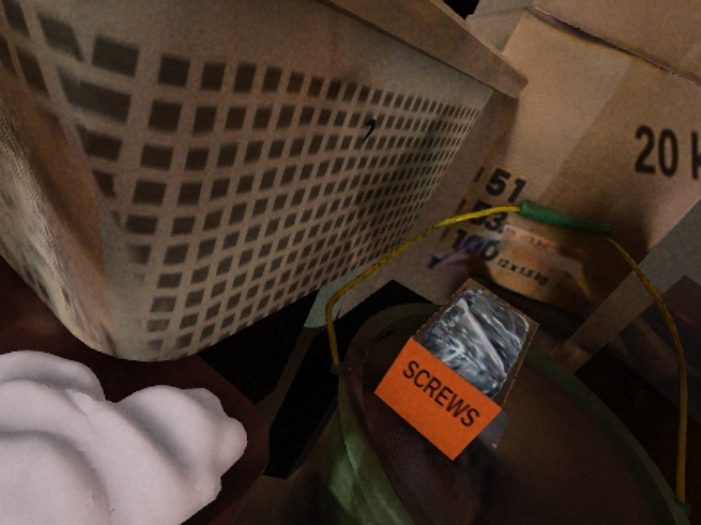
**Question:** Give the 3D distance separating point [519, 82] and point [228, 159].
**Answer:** 9.7 in

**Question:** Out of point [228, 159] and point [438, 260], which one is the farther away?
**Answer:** point [438, 260]

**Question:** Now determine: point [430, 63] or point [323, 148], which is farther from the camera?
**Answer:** point [430, 63]

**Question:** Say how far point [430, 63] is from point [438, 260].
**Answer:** 10.1 in

